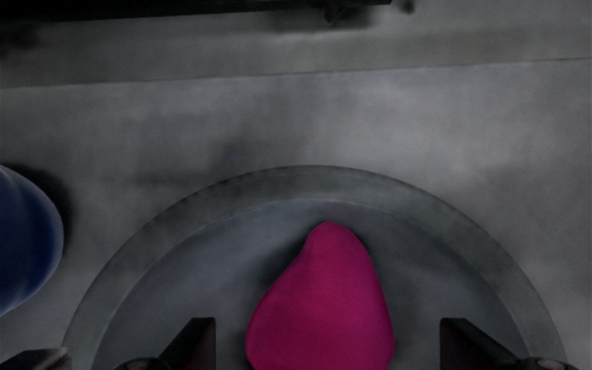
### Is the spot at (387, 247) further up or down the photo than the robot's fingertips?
Up.

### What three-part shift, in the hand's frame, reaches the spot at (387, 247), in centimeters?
right 2.7, up 2.7, forward 2.4

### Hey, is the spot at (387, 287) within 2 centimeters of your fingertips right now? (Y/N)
N.

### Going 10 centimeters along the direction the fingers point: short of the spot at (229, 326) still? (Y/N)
N.

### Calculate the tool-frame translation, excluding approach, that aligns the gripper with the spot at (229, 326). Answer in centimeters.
left 4.0, down 1.2

